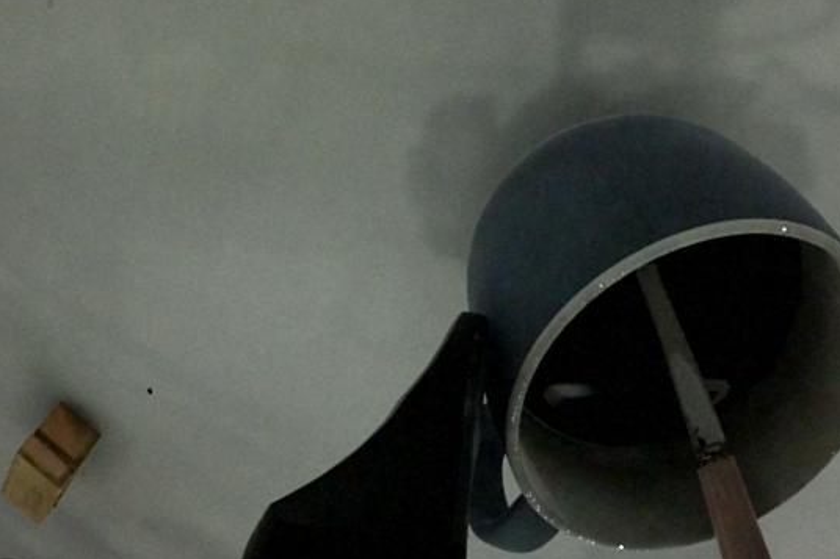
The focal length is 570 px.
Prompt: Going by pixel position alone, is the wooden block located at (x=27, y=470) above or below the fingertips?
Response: The wooden block located at (x=27, y=470) appears below the fingertips in the 2D image.

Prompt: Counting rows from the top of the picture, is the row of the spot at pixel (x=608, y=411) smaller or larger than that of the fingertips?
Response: The row number is larger for the spot at pixel (x=608, y=411).

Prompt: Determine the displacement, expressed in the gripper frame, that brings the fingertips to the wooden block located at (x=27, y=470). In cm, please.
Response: It needs 27.0 cm to the left, 11.6 cm down and 3.5 cm forward.

